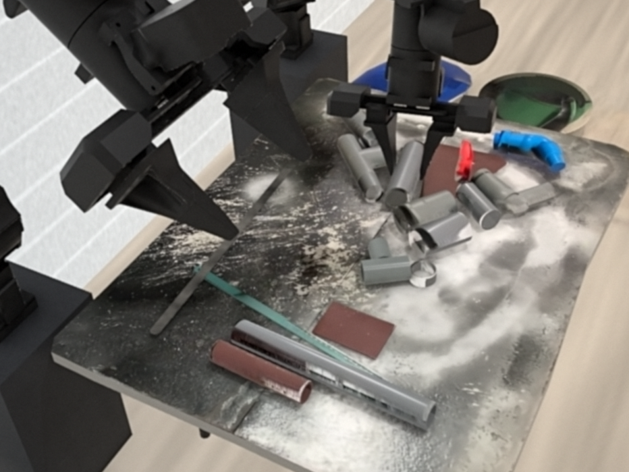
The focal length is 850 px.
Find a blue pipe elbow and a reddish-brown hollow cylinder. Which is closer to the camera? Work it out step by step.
Blue pipe elbow: at (542, 151), depth ≈ 99.6 cm
Reddish-brown hollow cylinder: at (226, 354), depth ≈ 79.1 cm
Compare the depths: 79.1 < 99.6
Closer: reddish-brown hollow cylinder
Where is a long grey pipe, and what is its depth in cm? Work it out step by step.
Location: (410, 408)
Endpoints: (233, 327), (434, 417)
Span in the image = √((434 - 233)² + (417 - 327)²) = 220 px
Physical span ≈ 20.7 cm
Depth = focal length × physical span / span in the image = 850 × 20.7 / 220 = 80.0 cm
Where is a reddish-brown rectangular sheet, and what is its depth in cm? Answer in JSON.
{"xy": [372, 333], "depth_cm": 82.4}
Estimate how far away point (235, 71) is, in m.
0.578
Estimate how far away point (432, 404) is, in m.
0.726
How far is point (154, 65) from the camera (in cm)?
50.0
